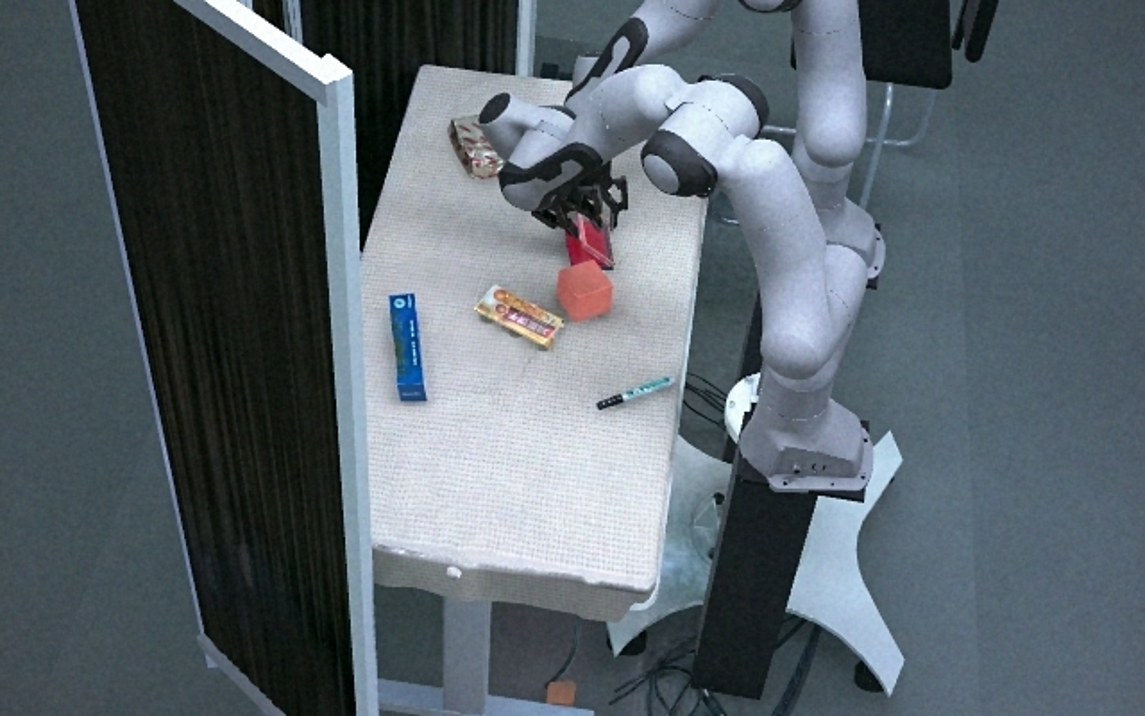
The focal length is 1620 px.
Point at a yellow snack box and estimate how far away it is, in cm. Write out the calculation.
Position in the image: (548, 326)
Edges: (484, 297), (556, 333)
Span in pixels = sqrt((556 - 484)^2 + (333 - 297)^2) = 80 px
Actual span: about 14.8 cm
Distance = focal length * actual span / span in pixels = 1620 * 14.8 / 80 = 299.7 cm
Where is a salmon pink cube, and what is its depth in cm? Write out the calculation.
Position in the image: (575, 292)
Edges: (576, 265), (593, 316)
Span in pixels = sqrt((593 - 576)^2 + (316 - 265)^2) = 54 px
Actual span: about 9.6 cm
Distance = focal length * actual span / span in pixels = 1620 * 9.6 / 54 = 288.0 cm
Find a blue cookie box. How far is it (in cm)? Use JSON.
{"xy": [407, 323], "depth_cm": 279.6}
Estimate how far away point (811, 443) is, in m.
2.619
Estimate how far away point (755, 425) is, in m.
2.658
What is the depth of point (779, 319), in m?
2.394
